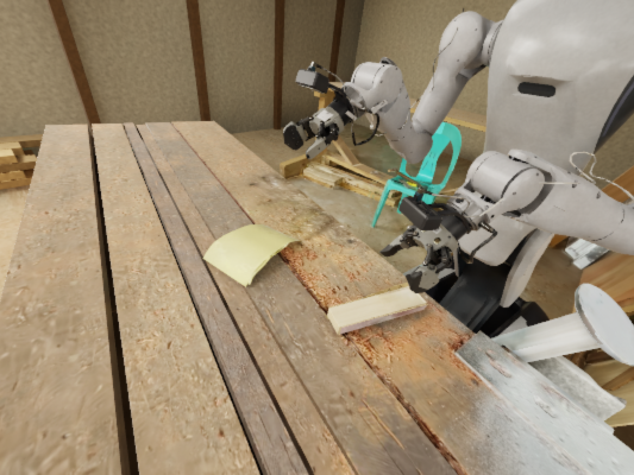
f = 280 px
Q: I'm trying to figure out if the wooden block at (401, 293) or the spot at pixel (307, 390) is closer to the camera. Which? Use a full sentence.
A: The nearer to the camera, of the wooden block at (401, 293) and the spot at pixel (307, 390), is the spot at pixel (307, 390).
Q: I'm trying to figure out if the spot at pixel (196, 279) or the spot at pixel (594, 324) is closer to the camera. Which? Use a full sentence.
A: The nearer to the camera, of the spot at pixel (196, 279) and the spot at pixel (594, 324), is the spot at pixel (594, 324).
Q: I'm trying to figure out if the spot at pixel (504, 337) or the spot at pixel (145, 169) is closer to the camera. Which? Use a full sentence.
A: The nearer to the camera, of the spot at pixel (504, 337) and the spot at pixel (145, 169), is the spot at pixel (504, 337).
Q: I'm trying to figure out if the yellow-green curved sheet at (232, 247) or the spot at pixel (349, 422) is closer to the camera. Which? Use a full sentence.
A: The nearer to the camera, of the yellow-green curved sheet at (232, 247) and the spot at pixel (349, 422), is the spot at pixel (349, 422).
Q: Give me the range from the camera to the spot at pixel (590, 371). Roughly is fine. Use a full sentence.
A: The spot at pixel (590, 371) sits 1.25 metres from the camera.
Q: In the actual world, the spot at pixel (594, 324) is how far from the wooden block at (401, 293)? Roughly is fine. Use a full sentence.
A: Measured in 3D, the distance from the spot at pixel (594, 324) to the wooden block at (401, 293) is 0.31 metres.
